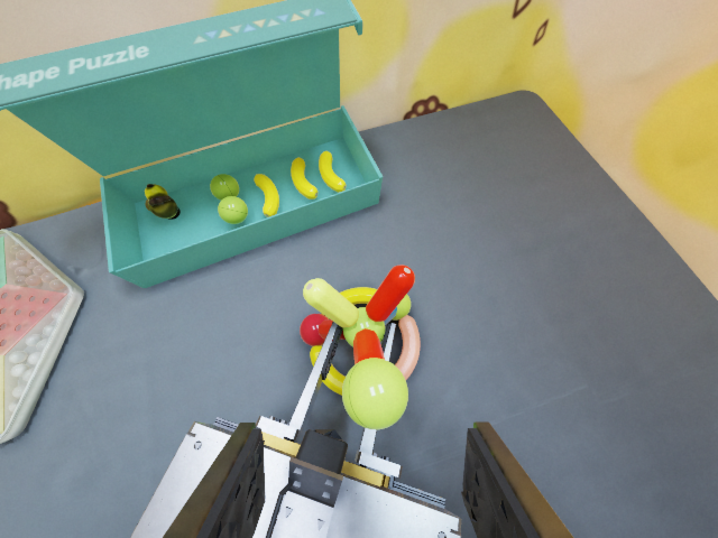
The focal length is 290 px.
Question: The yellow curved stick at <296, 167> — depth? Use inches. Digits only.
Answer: 15.0

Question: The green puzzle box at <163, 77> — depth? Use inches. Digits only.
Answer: 10.3

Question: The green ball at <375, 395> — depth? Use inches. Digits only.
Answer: 5.3

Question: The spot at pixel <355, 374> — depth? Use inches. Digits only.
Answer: 5.6

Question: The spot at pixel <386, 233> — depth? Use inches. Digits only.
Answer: 14.4

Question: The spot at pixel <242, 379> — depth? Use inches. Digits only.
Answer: 11.9

